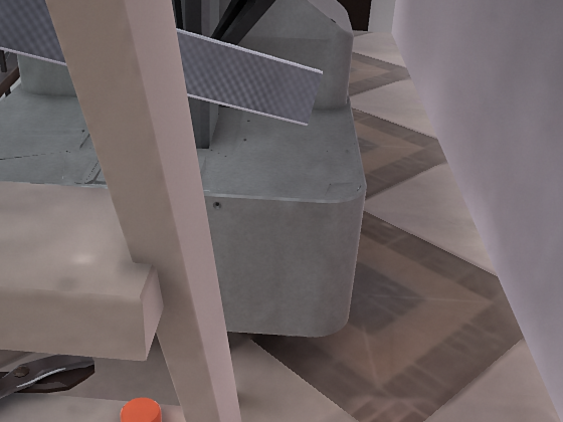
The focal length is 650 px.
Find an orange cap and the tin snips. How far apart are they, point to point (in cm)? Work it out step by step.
Orange cap: at (138, 410), depth: about 45.2 cm
Tin snips: at (51, 373), depth: about 48.2 cm
Offset across the image: about 7.2 cm
Depth offset = 48.2 - 45.2 = 3.0 cm
Total distance = sqrt(offset across the image^2 + depth offset^2) = sqrt(7.2^2 + 3.0^2) = 7.8 cm
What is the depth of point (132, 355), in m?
0.242
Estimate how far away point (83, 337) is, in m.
0.239
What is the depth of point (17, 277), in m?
0.237
